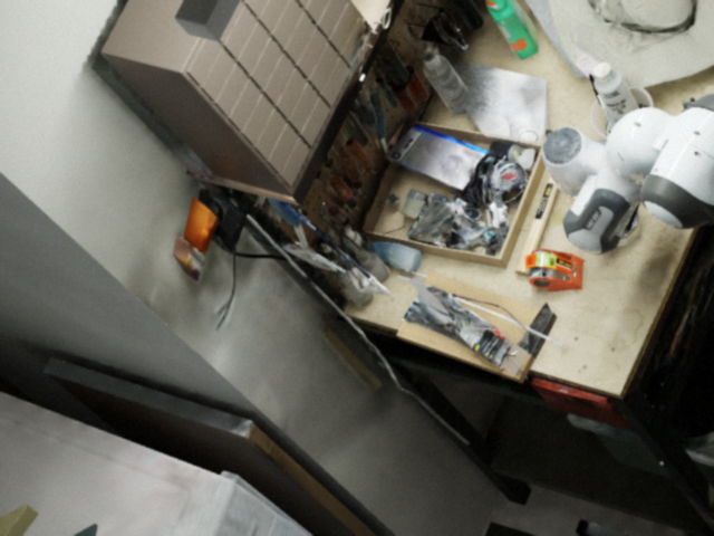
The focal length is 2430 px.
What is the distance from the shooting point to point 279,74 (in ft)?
12.641

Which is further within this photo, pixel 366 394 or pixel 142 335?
pixel 366 394

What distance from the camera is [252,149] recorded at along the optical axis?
385.1 centimetres

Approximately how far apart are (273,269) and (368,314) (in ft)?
0.717

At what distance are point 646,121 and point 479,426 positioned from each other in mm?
1580

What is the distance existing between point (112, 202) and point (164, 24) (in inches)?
14.59

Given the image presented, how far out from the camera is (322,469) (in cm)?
468.0

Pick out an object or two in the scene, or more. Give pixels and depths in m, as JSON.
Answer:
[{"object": "white leaflet", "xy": [526, 99], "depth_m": 4.537}, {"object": "red tool case", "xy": [566, 396], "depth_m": 4.319}, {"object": "green spray bottle", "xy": [512, 20], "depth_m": 4.511}]

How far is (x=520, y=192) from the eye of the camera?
14.516 feet

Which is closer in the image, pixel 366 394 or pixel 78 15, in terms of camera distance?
pixel 78 15

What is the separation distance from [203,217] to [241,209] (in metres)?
0.093

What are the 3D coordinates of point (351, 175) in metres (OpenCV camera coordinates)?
(-0.009, -0.168, 4.436)

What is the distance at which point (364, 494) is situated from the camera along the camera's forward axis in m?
4.821

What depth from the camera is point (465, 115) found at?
4.599 meters

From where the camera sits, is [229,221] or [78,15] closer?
[78,15]

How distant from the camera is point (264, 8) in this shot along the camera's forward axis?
378.0cm

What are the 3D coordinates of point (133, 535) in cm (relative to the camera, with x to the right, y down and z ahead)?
(-40.7, 48.6, 441.1)

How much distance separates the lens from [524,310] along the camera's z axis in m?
4.329
